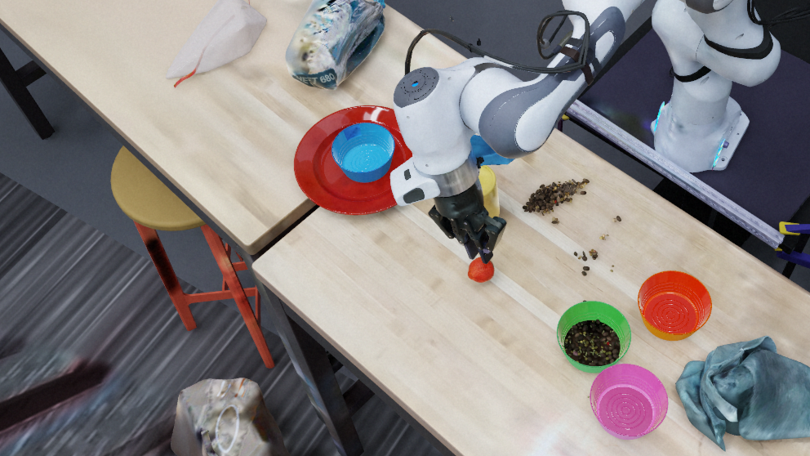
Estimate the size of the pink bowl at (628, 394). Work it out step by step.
Actual size ≈ 11.9 cm
Edges: (612, 366), (646, 434)
Apparent size = √((646 − 612)² + (434 − 366)²) = 76 px
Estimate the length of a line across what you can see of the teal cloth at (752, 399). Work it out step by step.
Actual size ≈ 16.2 cm
Edges: (740, 341), (762, 440)
Apparent size = √((762 − 740)² + (440 − 341)²) = 101 px
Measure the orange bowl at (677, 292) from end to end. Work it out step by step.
Actual size ≈ 12.3 cm
Edges: (642, 320), (706, 288)
Apparent size = √((706 − 642)² + (320 − 288)²) = 72 px
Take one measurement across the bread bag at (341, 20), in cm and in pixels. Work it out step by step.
Actual size ≈ 15.5 cm
Edges: (311, 1), (376, 43)
Apparent size = √((376 − 311)² + (43 − 1)²) = 77 px
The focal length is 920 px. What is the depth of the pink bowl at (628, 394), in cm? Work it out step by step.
Distance = focal length × actual size ÷ apparent size = 920 × 11.9 ÷ 76 = 144.1 cm
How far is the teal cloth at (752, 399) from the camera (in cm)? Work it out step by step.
Distance = focal length × actual size ÷ apparent size = 920 × 16.2 ÷ 101 = 147.6 cm
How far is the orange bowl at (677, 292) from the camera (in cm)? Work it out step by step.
Distance = focal length × actual size ÷ apparent size = 920 × 12.3 ÷ 72 = 157.2 cm
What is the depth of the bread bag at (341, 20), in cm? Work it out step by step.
Distance = focal length × actual size ÷ apparent size = 920 × 15.5 ÷ 77 = 185.2 cm
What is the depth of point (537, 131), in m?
1.216
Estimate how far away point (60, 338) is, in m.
2.645
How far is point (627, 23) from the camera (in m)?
3.227
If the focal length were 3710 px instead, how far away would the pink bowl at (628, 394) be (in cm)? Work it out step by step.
Distance = focal length × actual size ÷ apparent size = 3710 × 11.9 ÷ 76 = 580.9 cm
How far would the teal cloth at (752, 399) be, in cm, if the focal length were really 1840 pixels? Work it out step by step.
Distance = focal length × actual size ÷ apparent size = 1840 × 16.2 ÷ 101 = 295.1 cm
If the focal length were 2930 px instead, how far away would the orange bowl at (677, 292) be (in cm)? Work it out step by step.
Distance = focal length × actual size ÷ apparent size = 2930 × 12.3 ÷ 72 = 500.5 cm
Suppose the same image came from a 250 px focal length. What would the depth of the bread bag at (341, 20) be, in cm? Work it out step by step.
Distance = focal length × actual size ÷ apparent size = 250 × 15.5 ÷ 77 = 50.3 cm
